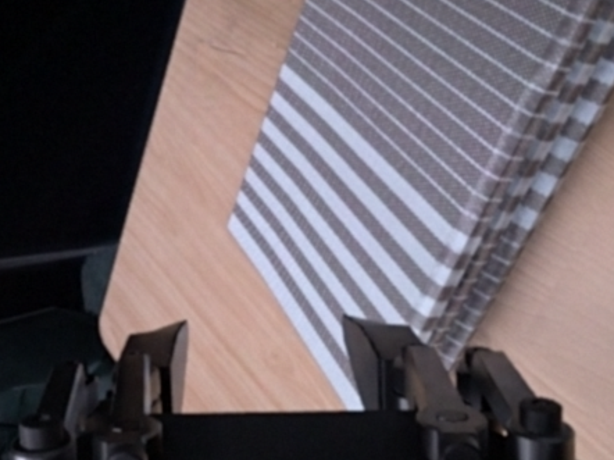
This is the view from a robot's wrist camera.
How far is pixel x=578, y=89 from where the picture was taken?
40.8 centimeters
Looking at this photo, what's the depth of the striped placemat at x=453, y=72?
43.5 centimeters
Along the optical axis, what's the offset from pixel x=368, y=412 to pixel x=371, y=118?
34.7 centimeters
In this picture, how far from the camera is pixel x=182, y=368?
21.0 centimeters
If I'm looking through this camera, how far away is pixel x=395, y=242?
47.7 centimeters
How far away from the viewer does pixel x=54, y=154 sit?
170.7 centimeters
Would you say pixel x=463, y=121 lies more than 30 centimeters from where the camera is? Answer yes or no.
yes
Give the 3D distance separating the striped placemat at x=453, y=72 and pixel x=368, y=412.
31.8 centimeters
